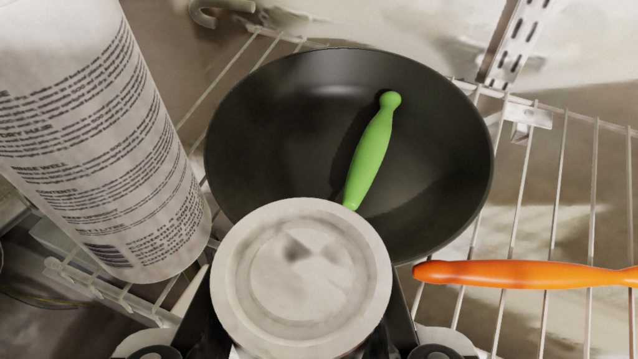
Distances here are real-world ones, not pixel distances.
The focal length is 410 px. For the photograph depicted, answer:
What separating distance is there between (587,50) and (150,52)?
531 millimetres

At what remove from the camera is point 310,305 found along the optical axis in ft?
0.313

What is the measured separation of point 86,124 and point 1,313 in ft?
5.668

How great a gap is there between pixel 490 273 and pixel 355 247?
187mm

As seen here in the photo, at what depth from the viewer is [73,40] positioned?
5.50 inches

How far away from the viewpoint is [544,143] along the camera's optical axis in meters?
0.442

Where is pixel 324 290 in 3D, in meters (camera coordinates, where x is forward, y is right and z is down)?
(0.098, 0.001, 0.026)

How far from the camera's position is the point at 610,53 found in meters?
0.349

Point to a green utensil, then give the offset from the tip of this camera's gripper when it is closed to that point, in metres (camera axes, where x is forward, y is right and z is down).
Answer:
(377, 129), offset (0.182, 0.048, -0.070)

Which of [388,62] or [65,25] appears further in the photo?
[388,62]

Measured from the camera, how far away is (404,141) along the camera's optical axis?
0.338 metres

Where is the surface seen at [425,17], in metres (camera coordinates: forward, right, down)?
(0.390, 0.100, -0.152)

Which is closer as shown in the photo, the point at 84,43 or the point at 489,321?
the point at 84,43

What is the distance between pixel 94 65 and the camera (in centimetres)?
15.1

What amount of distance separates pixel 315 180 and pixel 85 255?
4.712 feet

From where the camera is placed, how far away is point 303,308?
9.5cm

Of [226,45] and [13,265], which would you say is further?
[13,265]

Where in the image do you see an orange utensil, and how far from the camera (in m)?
[470,272], 0.261 m

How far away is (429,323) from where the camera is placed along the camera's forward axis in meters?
0.914
